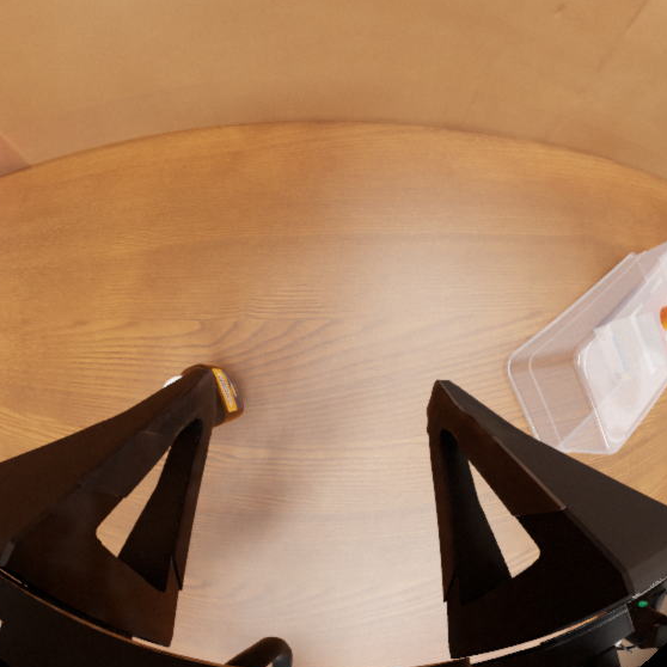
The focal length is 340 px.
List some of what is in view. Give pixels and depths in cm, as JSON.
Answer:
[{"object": "clear plastic container", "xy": [628, 349], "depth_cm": 23.1}]

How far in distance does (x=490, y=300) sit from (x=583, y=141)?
0.331 metres

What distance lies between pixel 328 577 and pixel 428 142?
50.9 cm

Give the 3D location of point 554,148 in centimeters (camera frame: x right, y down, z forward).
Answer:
(33.8, -26.5, 37.6)

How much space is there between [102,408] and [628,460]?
64.8cm

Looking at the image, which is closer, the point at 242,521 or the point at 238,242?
the point at 242,521

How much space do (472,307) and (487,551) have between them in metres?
0.295

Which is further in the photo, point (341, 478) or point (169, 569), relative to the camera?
point (341, 478)

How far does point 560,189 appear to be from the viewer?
0.364 metres

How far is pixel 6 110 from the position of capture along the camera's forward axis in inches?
8.61

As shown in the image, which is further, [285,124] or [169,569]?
[285,124]

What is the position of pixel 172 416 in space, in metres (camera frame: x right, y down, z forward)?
(-0.036, 0.019, 0.068)

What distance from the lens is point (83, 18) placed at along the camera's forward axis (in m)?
0.153

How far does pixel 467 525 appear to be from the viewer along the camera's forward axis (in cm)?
7.4

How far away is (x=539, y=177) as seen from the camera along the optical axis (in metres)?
0.365

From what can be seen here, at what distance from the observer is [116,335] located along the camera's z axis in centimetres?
31.0

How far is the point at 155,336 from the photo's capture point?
312 millimetres

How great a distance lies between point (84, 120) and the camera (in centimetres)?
28.9
